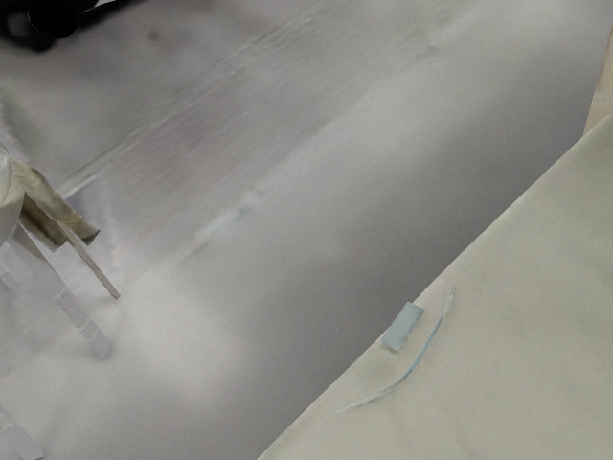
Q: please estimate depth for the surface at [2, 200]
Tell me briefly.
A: 886 mm or so.
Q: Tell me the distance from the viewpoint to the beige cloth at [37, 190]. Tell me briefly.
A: That's 951 mm.
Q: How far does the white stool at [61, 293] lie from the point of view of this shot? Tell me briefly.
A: Depth: 1094 mm.
